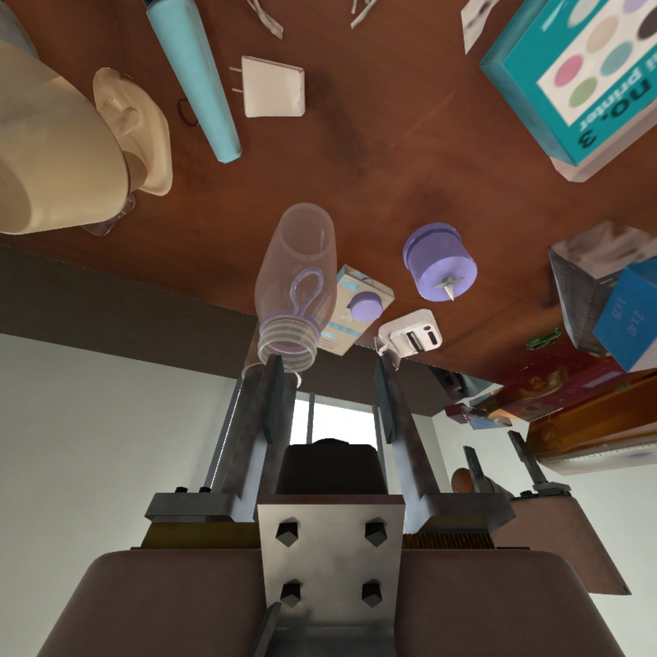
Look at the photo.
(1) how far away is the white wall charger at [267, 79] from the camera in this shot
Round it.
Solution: Around 21 centimeters.
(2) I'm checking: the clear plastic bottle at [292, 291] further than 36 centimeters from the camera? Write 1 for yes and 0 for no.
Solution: 0
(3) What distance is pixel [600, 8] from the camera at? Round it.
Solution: Around 16 centimeters.
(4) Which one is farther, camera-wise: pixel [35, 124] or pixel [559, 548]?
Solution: Pixel [559, 548].
